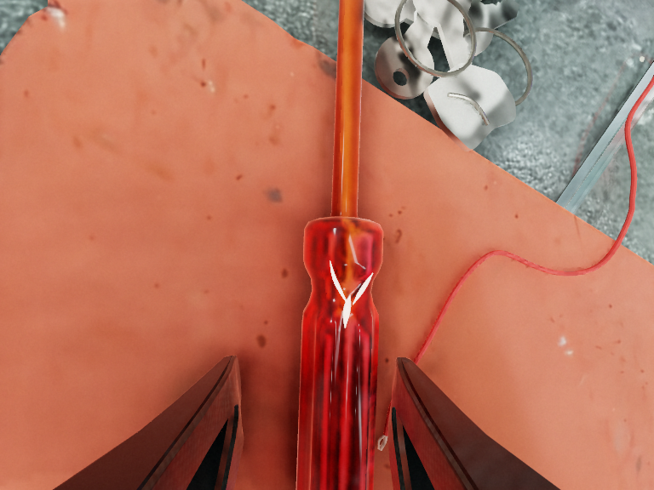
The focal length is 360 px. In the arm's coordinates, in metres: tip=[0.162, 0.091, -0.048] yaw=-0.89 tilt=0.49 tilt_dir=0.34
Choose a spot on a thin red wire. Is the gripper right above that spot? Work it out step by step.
Thin red wire: pixel (622, 230)
Spot straight below the gripper: (310, 369)
Offset right in the picture ≈ 0.110 m
Offset up in the picture ≈ 0.042 m
Picture right, in the arm's axes = (cos(yaw), sin(yaw)) = (cos(-0.89), sin(-0.89)) = (0.629, -0.777)
Picture up, in the arm's axes = (-sin(yaw), cos(yaw)) = (0.777, 0.629)
Move = offset right · picture right + offset up · picture up = 0.110 · (0.629, -0.777) + 0.042 · (0.777, 0.629) = (0.102, -0.059) m
New position = tip + move = (0.162, 0.091) + (0.102, -0.059) = (0.264, 0.032) m
Length of the move = √(0.102² + (-0.059)²) = 0.118 m
Lined up (within 0.02 m)? 0.118 ≥ 0.02, so no
